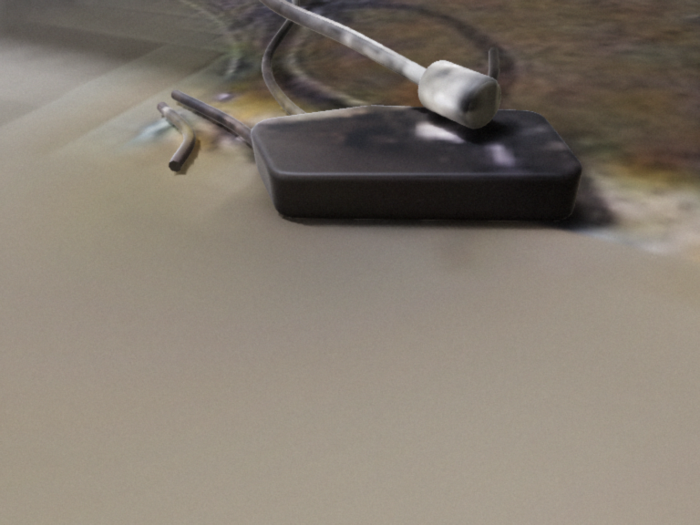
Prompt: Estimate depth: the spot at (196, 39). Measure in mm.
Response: 486 mm.

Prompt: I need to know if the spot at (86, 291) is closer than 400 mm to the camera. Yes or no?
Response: Yes.

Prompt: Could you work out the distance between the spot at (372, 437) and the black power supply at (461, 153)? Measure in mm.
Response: 139 mm.

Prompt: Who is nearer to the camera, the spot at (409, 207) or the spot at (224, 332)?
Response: The spot at (224, 332).

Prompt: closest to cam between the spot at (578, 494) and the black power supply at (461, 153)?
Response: The spot at (578, 494).

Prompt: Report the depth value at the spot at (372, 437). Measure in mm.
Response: 183 mm.

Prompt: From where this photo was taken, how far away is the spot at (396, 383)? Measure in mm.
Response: 198 mm.

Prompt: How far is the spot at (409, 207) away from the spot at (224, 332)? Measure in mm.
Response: 99 mm.

